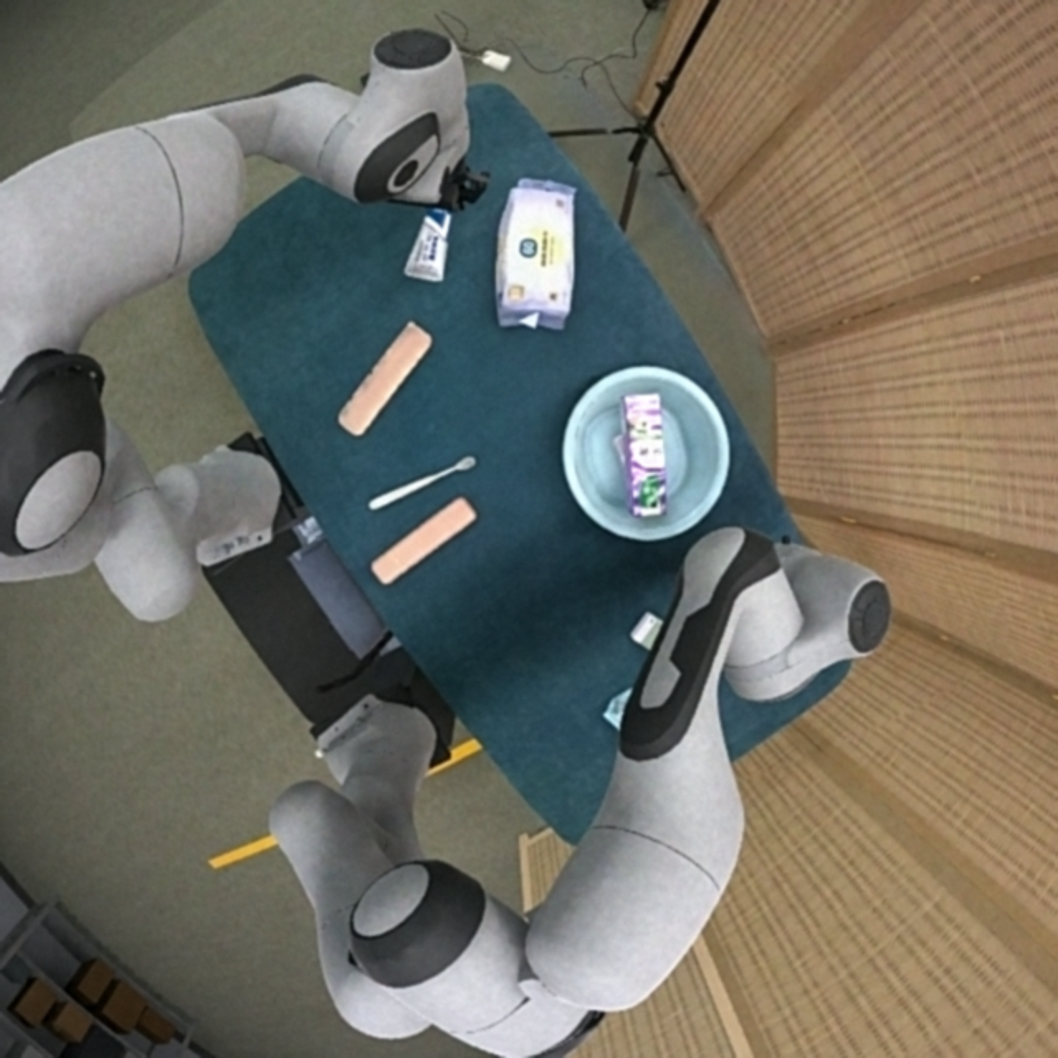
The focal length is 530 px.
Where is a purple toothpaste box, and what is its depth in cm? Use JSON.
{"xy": [645, 491], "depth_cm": 78.5}
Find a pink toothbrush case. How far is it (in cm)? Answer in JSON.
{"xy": [435, 528], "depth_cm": 83.9}
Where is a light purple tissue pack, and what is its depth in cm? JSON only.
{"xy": [539, 228], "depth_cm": 72.1}
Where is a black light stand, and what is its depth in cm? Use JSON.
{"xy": [638, 157], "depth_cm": 126.3}
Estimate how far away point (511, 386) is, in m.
0.831
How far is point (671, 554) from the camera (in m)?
0.884
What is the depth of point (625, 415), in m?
0.772
